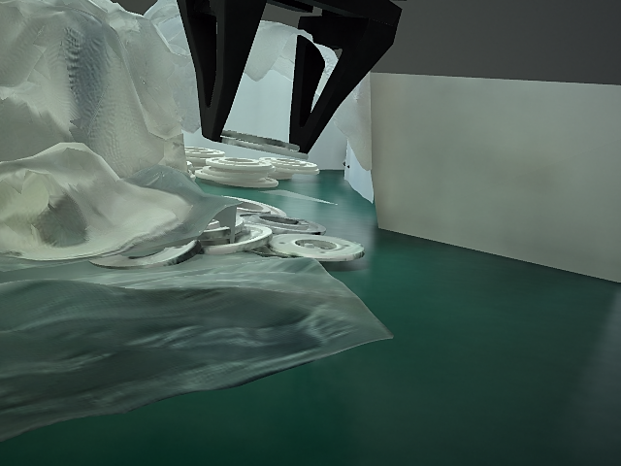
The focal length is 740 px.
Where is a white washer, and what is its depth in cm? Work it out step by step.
Location: (231, 173)
Edge pixels: (202, 169), (266, 177)
Span in pixels = sqrt((266 - 202)**2 + (177 - 169)**2) = 64 px
Physical span ~ 4.8 cm
Depth = focal length * physical span / span in pixels = 740 * 4.8 / 64 = 55.5 cm
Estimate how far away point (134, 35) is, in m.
0.392
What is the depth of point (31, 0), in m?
0.344
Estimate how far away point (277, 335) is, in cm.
16.8
